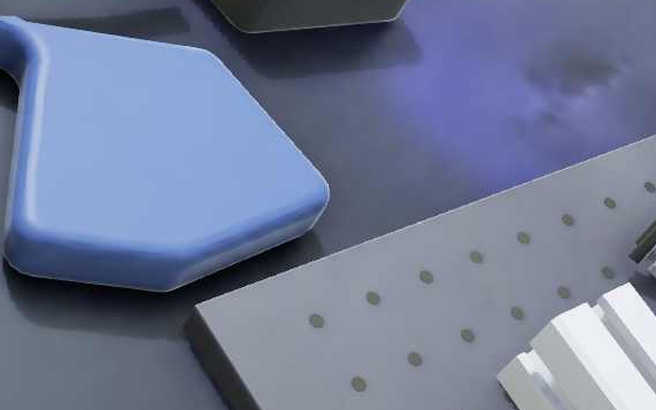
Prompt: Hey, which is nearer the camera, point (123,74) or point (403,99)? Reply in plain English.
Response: Point (123,74), it seems.

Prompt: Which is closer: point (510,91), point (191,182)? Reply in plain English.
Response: Point (191,182) is closest.

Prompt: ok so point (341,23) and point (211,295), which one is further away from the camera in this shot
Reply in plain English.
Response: It would be point (341,23).

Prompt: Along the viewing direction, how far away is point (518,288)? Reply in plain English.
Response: I'd estimate 50.0 centimeters.

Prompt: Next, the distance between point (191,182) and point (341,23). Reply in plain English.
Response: It comes to 13.3 centimeters.

